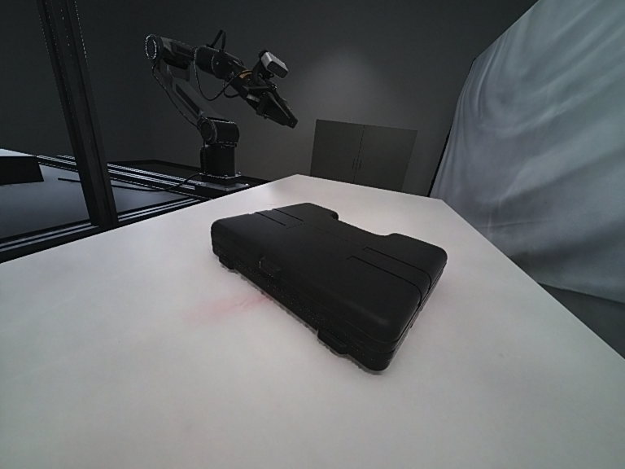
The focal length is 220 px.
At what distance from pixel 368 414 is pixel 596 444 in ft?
0.541

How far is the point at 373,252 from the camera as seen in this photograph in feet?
0.908

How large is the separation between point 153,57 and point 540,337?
1003 millimetres

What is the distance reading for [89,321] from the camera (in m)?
0.202

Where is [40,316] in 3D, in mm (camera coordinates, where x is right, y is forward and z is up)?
(-243, 200, -73)

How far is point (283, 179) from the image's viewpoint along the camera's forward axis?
3.180ft

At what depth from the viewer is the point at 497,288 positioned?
345 mm

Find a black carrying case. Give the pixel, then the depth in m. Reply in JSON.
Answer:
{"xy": [369, 281], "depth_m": 0.214}

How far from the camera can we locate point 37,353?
0.170 m

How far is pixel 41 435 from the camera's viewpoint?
12.9cm

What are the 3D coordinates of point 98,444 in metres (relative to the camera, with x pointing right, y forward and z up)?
(-0.122, 0.128, -0.120)

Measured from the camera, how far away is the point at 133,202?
0.570 m

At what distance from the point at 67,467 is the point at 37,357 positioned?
0.095 metres

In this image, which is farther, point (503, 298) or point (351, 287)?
point (503, 298)

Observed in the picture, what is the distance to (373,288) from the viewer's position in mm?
204

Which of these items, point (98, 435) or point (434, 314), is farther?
point (434, 314)

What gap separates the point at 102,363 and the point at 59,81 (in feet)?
1.445
